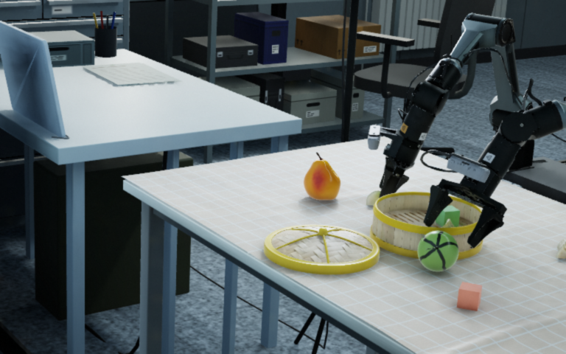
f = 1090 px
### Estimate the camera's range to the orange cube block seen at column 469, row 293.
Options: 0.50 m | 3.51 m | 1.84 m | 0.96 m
1.84 m

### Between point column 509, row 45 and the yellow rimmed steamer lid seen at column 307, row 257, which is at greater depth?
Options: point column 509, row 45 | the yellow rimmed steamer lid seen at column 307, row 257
point column 509, row 45

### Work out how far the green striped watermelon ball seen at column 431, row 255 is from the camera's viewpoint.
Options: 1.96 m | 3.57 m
1.96 m

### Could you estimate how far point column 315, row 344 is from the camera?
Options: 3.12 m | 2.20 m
3.12 m

